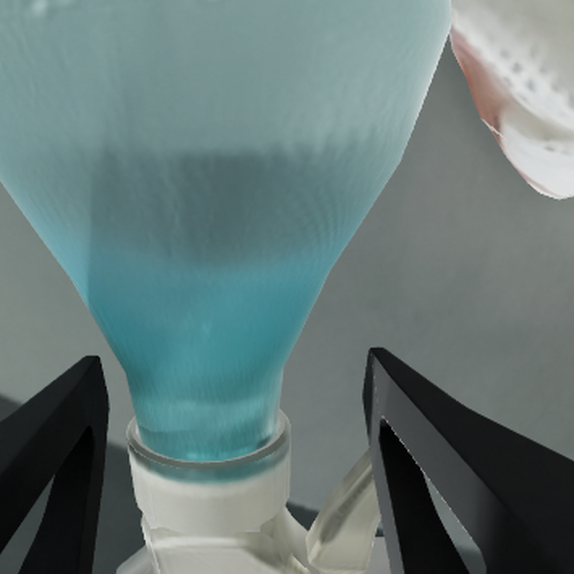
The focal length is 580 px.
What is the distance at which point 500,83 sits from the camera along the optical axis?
175 millimetres

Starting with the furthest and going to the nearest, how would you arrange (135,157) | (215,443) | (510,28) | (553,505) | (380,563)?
1. (510,28)
2. (380,563)
3. (215,443)
4. (135,157)
5. (553,505)

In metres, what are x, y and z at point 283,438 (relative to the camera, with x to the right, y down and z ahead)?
(0.000, 0.030, 0.114)

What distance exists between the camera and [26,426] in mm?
78

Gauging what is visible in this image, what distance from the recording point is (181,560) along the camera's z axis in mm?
118

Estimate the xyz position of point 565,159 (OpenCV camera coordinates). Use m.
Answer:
(0.090, -0.039, 0.171)

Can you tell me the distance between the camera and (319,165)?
0.274ft

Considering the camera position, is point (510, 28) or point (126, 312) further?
point (510, 28)

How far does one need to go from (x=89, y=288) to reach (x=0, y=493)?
0.136 feet

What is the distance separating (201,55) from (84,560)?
0.09 m

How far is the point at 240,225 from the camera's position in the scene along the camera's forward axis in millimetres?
85

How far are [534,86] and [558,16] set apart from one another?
0.92 inches

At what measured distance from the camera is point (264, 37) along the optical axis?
7.2 cm

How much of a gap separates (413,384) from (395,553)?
3.3cm

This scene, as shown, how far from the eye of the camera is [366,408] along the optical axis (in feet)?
0.39

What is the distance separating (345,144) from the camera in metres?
0.08

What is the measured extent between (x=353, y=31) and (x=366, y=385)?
72 mm

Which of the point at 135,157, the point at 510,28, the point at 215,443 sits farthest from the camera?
the point at 510,28

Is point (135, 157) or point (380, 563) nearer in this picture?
point (135, 157)

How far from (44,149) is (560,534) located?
83 mm

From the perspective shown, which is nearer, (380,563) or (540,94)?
(380,563)

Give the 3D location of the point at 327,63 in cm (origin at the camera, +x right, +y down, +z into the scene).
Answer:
(0.6, -3.0, 7.6)

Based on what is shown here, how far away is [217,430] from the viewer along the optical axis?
104 mm
